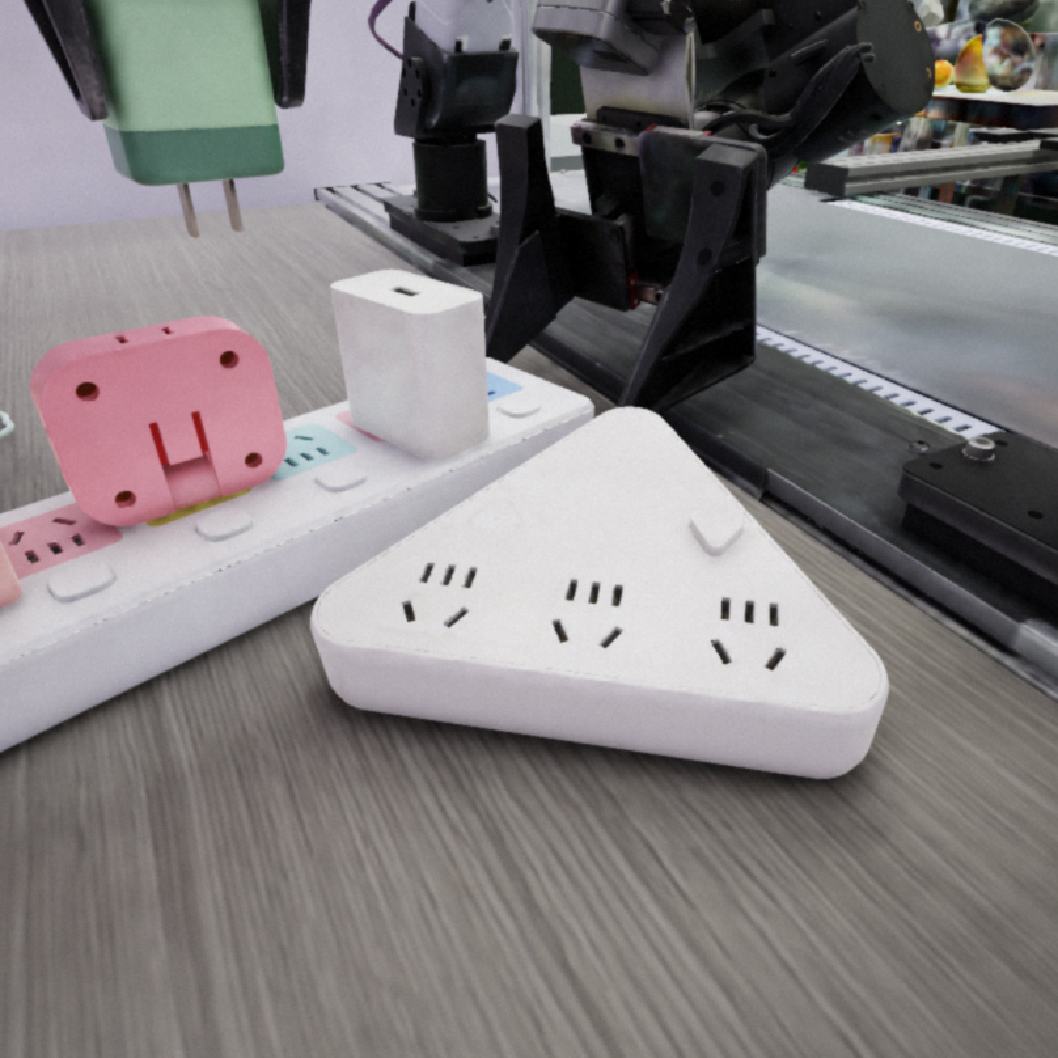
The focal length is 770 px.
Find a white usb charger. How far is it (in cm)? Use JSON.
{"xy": [406, 354], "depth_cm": 26.4}
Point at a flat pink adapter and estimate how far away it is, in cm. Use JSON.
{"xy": [210, 406], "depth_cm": 24.3}
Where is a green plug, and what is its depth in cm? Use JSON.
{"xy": [160, 87], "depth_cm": 19.4}
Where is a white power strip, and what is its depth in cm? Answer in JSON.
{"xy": [618, 541], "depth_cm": 22.4}
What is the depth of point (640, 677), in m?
0.190
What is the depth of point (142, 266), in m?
0.619
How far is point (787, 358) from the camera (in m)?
0.454
